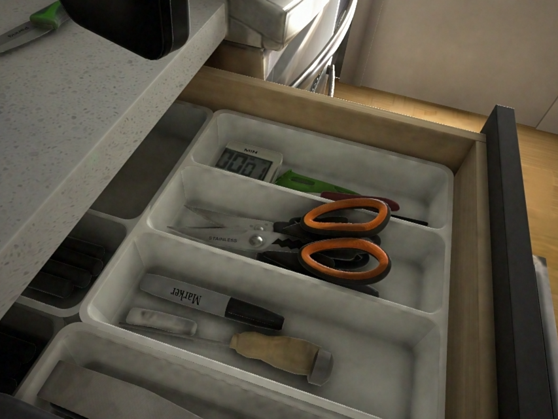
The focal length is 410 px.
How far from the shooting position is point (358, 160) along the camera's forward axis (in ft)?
1.561

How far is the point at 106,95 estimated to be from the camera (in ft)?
1.013

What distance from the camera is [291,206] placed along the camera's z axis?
42.3 centimetres

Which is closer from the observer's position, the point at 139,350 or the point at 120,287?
the point at 139,350

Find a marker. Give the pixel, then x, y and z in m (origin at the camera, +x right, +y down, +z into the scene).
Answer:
(238, 306), at (-0.036, 0.085, 0.359)

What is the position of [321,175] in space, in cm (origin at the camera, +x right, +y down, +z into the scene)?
(5.1, -4.1, 49.9)

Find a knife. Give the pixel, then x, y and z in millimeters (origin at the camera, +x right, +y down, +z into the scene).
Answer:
(6, 40), at (-225, -139, 338)

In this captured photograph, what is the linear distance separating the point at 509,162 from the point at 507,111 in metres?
0.081

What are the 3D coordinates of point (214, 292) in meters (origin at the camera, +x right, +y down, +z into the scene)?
(-0.058, 0.075, 0.368)

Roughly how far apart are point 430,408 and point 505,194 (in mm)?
182

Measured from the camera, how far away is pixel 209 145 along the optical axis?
47.6 centimetres

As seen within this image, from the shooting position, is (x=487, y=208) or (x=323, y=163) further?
(x=323, y=163)

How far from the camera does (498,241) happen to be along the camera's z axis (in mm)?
326

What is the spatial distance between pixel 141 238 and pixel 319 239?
16.2 cm

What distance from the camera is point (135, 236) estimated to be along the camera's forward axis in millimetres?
361

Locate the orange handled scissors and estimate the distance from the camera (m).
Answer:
(285,252), 0.372 m

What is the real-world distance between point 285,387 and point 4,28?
380mm

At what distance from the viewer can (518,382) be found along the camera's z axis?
0.245 metres

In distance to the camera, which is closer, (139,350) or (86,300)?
(139,350)

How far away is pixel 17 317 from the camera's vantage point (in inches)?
12.85
